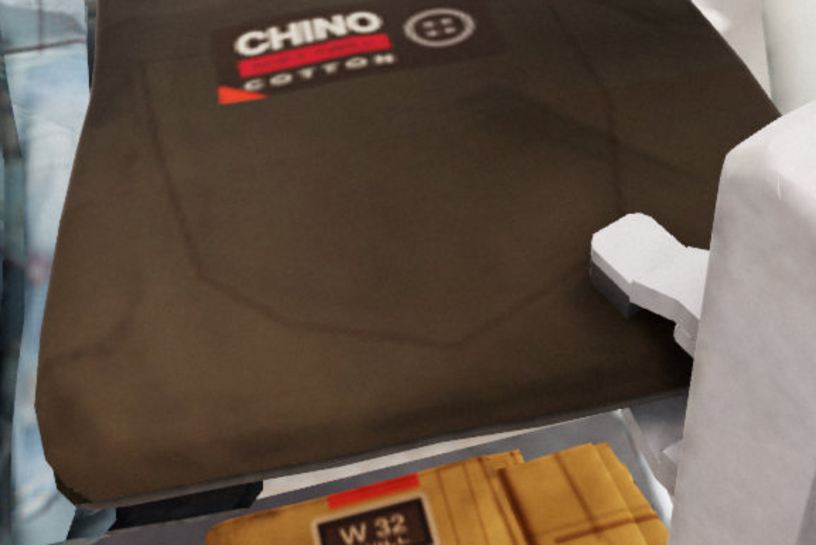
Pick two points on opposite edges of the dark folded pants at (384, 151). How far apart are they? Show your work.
True size: about 19.5 cm
Edge pixels: (62, 211), (759, 82)
Size in the image = sqrt((759 - 62)^2 + (211 - 82)^2) = 709 px
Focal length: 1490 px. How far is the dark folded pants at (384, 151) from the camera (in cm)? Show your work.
Depth = focal length * true size / size in the image = 1490 * 19.5 / 709 = 41.0 cm
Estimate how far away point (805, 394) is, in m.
0.294
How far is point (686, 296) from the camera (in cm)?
33.6
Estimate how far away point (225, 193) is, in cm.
39.9
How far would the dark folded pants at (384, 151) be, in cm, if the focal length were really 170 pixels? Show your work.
Depth = focal length * true size / size in the image = 170 * 19.5 / 709 = 4.7 cm
